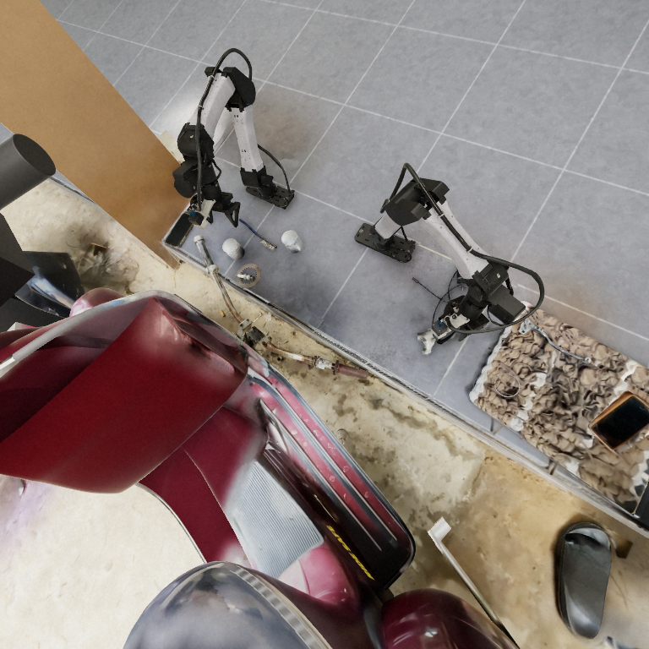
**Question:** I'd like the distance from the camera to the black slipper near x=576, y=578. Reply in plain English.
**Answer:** That's 37.9 inches.

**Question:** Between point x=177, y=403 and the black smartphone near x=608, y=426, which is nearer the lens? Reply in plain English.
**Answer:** Point x=177, y=403 is closest.

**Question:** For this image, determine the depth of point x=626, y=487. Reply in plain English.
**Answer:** Looks like 33.8 inches.

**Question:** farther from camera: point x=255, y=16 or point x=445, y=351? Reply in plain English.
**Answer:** Farther: point x=255, y=16

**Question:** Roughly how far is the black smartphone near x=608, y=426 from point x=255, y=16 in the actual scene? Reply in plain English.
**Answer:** 85.7 inches

